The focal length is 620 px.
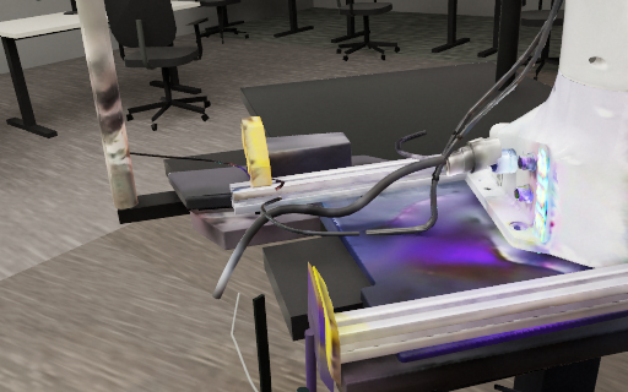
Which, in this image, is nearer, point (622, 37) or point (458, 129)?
point (622, 37)

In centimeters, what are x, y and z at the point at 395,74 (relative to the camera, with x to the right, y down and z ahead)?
(16.3, -24.4, 123.8)

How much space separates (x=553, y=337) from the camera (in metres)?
0.449

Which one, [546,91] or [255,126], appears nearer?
[255,126]

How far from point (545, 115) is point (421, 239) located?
0.503ft

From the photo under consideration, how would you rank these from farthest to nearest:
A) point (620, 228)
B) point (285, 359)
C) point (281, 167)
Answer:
point (285, 359) > point (281, 167) > point (620, 228)

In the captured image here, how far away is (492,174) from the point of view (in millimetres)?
635

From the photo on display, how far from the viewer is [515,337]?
0.447 meters

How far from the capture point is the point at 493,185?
2.038 feet

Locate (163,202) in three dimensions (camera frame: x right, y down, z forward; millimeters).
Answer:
(-181, 8, 746)

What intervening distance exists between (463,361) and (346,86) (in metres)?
0.808

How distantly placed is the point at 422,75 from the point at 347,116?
294 millimetres

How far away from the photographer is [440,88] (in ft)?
3.703

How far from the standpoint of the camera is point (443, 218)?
0.610 metres

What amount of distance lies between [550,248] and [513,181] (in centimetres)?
8.7

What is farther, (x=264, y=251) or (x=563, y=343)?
(x=264, y=251)

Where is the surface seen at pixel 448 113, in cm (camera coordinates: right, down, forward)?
(21.6, -13.3, 99.7)

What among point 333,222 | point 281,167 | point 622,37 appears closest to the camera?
point 622,37

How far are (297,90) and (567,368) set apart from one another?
27.75 inches

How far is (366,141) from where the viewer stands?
0.894 m

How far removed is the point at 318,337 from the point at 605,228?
0.247 m

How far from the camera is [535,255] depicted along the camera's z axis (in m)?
0.541

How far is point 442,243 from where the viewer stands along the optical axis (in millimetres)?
566
